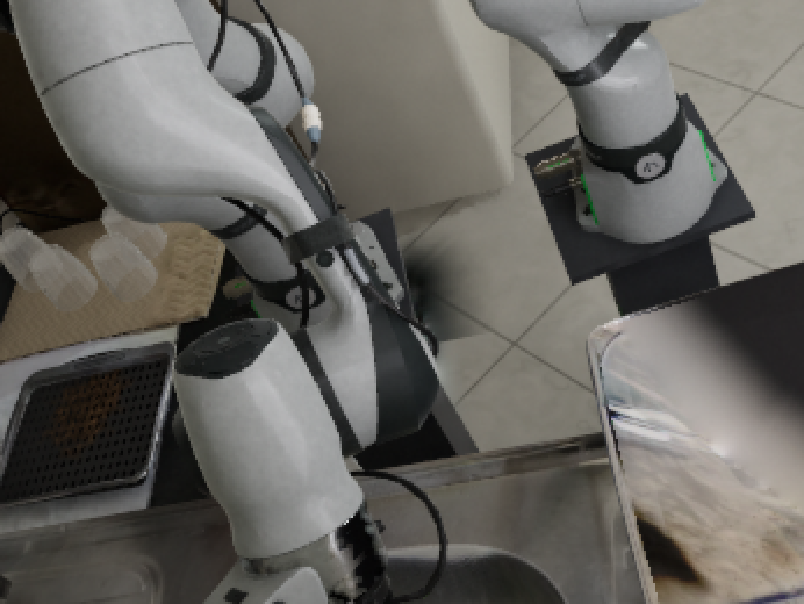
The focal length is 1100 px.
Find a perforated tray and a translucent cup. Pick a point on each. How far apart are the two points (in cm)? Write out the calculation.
Perforated tray: at (110, 365), depth ≈ 162.3 cm
Translucent cup: at (52, 259), depth ≈ 171.2 cm
Offset across the image ≈ 19.8 cm
Depth offset = 171.2 - 162.3 = 8.9 cm
Total distance = √(offset across the image² + depth offset²) = √(19.8² + 8.9²) = 21.7 cm
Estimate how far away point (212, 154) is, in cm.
73.0
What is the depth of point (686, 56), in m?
2.880
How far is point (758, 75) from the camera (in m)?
2.748
